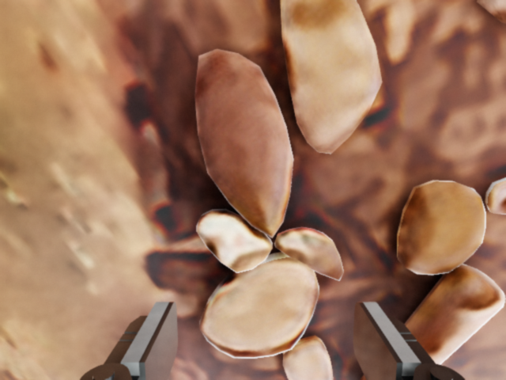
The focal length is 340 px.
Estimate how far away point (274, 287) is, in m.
0.131
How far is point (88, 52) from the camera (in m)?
0.108
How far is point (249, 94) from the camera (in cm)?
10.1
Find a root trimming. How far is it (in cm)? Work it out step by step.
Pixel: (249, 298)
Edges: (218, 285), (305, 329)
Apparent size = √((305 - 218)² + (329 - 285)²) = 97 px
True size ≈ 4.0 cm
Distance = focal length × true size / apparent size = 340 × 4.0 / 97 = 14.0 cm
